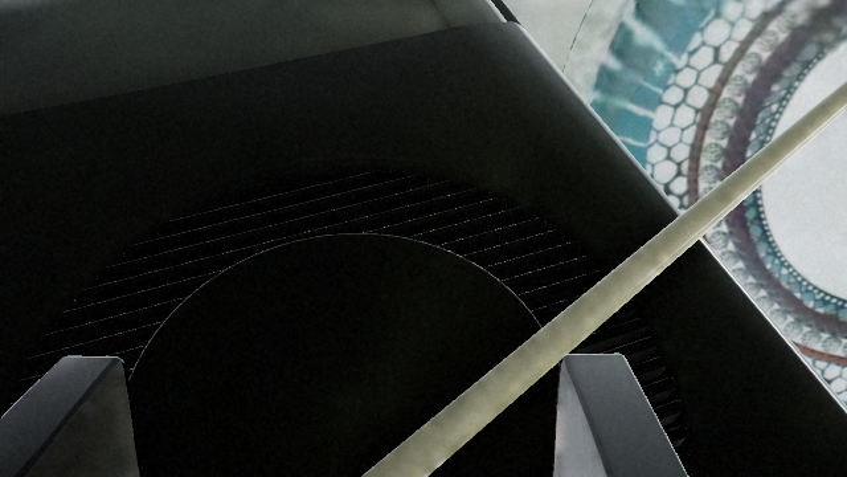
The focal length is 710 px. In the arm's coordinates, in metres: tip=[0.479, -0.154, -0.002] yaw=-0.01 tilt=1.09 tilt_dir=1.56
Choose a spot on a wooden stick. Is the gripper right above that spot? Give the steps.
Wooden stick: at (659, 251)
Where the gripper would land: below the picture
Gap right in the picture ≈ 0.056 m
Gap up in the picture ≈ 0.046 m
Picture right, in the arm's axes = (cos(yaw), sin(yaw)) = (cos(-0.01), sin(-0.01)) = (1.000, -0.010)
Picture up, in the arm's axes = (-sin(yaw), cos(yaw)) = (0.010, 1.000)
Move = gap right × picture right + gap up × picture up = 0.056 × (1.000, -0.010) + 0.046 × (0.010, 1.000) = (0.056, 0.045) m
Target = tip + move = (0.479, -0.154) + (0.056, 0.045) = (0.535, -0.109) m
Distance to move = √(0.056² + 0.045²) = 0.072 m
Lined up (within 0.02 m)? 0.072 ≥ 0.02, so no
